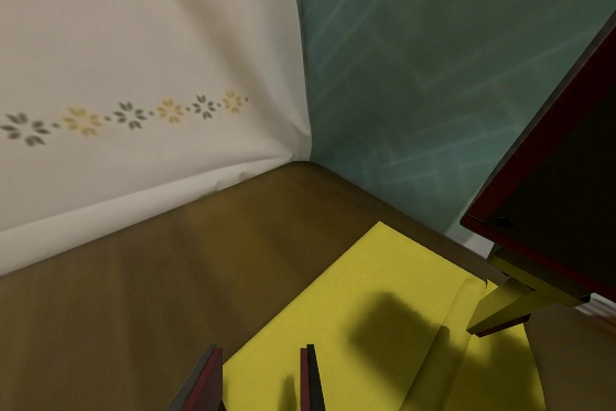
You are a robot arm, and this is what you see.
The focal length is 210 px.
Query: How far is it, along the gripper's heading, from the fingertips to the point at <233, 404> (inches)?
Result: Still 1.3 in.
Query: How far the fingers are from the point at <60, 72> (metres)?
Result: I estimate 0.302 m.
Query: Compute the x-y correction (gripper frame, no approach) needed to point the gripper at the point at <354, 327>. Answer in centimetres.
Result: The alignment correction needed for the point at <354, 327> in the gripper's frame is 6.2 cm to the right and 2.3 cm down.
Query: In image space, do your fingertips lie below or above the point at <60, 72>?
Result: In the photo, the fingertips are below the point at <60, 72>.
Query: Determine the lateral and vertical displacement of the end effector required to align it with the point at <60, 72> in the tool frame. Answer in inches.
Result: It's 8.1 in to the left and 7.8 in up.
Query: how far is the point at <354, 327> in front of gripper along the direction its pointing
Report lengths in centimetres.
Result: The point at <354, 327>: 6.6 cm.
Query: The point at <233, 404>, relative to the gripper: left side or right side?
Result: Left, judging by the image.
